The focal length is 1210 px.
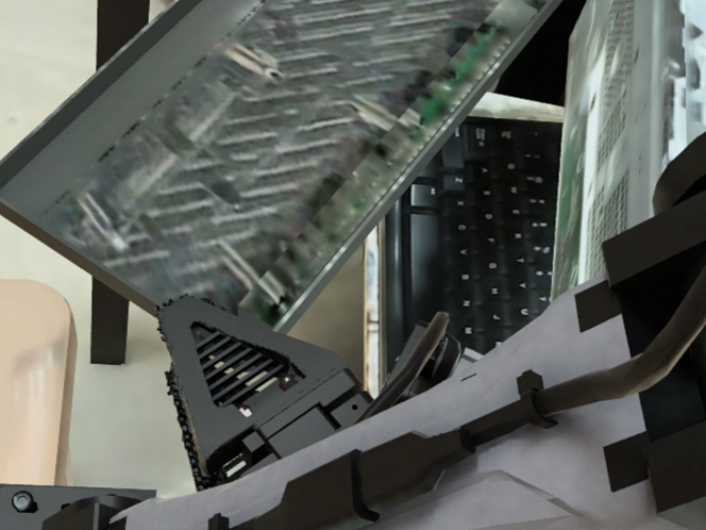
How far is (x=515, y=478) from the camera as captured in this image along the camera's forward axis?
0.907 ft

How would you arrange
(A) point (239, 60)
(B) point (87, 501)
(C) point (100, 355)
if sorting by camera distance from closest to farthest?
(B) point (87, 501)
(A) point (239, 60)
(C) point (100, 355)

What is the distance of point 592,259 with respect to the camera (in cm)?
60.5

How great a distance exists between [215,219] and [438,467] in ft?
1.026

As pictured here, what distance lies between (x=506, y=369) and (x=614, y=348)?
0.030 metres

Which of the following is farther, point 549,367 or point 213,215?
point 213,215

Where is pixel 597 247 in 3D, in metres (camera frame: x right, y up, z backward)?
(0.121, 0.009, -0.602)

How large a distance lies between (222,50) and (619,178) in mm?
214

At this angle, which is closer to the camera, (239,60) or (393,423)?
(393,423)

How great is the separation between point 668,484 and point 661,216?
0.061m

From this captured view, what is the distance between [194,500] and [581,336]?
14.1 cm

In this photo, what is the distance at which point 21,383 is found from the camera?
3.133ft

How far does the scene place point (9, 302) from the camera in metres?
0.991

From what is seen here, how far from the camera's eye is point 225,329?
494mm

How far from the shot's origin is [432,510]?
11.49 inches

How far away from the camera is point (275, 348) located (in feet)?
1.582

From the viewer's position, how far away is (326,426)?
458 mm

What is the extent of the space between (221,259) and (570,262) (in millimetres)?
196

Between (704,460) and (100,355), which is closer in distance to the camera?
(704,460)

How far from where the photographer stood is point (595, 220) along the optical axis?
61.6 cm

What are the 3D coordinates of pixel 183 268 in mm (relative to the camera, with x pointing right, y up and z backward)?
(-79, -2, -560)

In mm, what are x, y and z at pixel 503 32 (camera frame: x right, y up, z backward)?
(79, 122, -634)

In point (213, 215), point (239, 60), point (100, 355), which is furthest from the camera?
point (100, 355)
